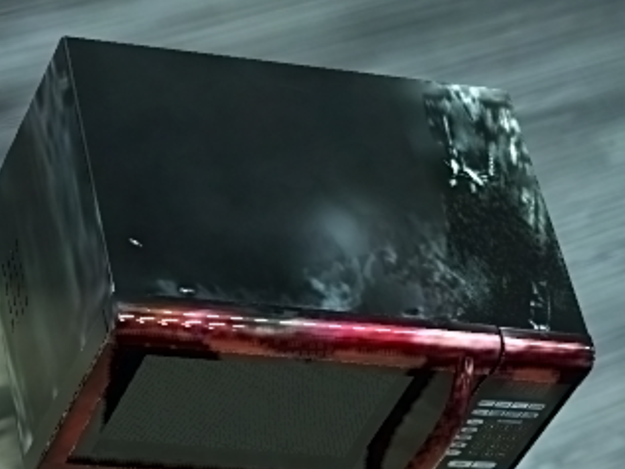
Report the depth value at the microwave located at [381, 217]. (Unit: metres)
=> ~2.45 meters
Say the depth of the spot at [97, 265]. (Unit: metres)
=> ~2.30 meters
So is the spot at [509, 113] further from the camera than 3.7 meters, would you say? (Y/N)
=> N
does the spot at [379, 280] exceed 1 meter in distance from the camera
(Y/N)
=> Y
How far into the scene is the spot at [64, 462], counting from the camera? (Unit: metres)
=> ~2.40 meters
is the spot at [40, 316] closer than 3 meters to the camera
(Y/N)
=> Y
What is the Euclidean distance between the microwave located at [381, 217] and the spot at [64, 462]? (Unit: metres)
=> ~0.37 meters
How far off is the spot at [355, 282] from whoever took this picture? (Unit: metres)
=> ~2.38 meters
